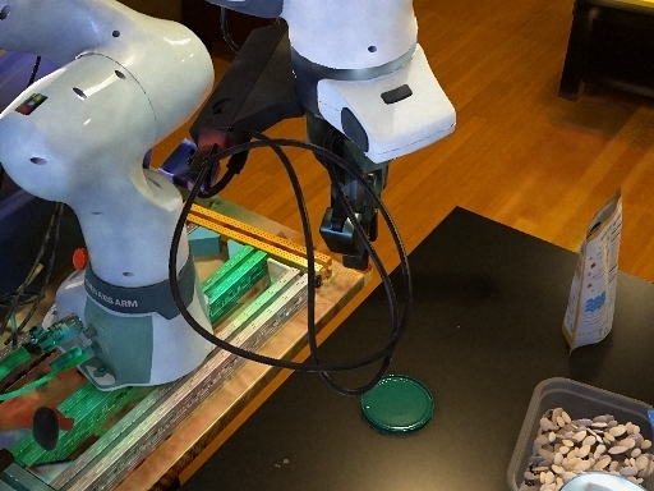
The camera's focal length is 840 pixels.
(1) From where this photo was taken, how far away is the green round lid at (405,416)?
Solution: 99.6 cm
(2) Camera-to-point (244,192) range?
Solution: 261.7 cm
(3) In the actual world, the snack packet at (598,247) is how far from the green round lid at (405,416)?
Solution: 30.2 cm
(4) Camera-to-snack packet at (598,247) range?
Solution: 99.2 cm
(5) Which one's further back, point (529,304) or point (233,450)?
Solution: Point (529,304)
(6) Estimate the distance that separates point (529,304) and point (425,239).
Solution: 19.1 cm
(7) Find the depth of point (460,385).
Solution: 104.1 cm
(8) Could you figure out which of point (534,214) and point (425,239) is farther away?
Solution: Point (534,214)
